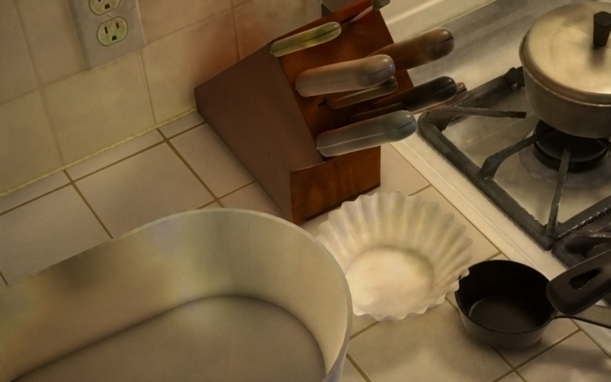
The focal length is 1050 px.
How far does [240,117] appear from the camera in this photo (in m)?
1.049

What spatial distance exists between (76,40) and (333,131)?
31.4cm

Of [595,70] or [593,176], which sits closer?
[595,70]

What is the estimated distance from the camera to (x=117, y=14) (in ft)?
3.387

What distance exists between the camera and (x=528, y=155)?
115.3cm

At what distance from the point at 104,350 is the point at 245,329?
0.091m

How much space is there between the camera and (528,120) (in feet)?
3.941

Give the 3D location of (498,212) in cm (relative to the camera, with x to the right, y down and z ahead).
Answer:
(19.6, 2.2, 106.4)

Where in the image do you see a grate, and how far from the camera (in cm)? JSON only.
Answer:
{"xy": [434, 129], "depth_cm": 114.4}

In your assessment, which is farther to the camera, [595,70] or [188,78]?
[188,78]

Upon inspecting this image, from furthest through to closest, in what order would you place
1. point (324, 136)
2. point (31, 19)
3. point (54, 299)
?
1. point (31, 19)
2. point (324, 136)
3. point (54, 299)

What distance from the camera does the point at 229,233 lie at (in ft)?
2.194

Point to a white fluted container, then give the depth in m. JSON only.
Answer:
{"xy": [408, 256], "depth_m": 1.012}

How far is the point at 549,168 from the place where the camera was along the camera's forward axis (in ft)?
3.711

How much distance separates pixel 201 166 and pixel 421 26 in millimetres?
274

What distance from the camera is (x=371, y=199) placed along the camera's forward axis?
3.281ft

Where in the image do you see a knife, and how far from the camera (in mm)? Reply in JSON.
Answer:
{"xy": [447, 89], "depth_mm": 802}

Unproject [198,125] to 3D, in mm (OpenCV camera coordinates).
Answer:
(-119, -73, 1159)

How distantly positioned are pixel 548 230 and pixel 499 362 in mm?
164

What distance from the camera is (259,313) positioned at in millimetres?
686

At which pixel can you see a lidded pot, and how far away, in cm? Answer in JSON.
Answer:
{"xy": [540, 101], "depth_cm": 108.8}
